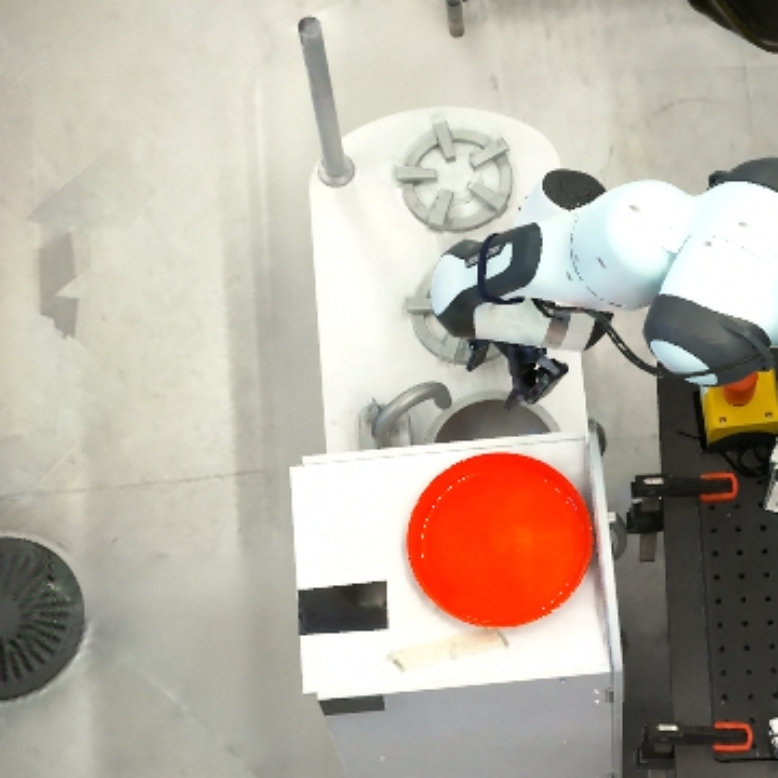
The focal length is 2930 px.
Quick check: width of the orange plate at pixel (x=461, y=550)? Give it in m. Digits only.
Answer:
0.18
